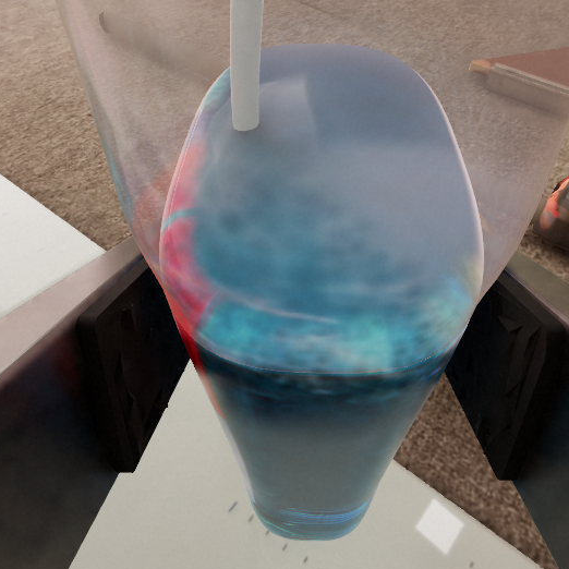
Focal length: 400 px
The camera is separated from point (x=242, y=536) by 0.18 metres.
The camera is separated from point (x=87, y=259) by 0.28 metres.
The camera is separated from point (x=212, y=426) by 0.21 metres.
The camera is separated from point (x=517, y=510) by 0.19 metres.
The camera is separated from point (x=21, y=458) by 0.03 metres.
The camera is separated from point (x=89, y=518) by 0.04 metres.
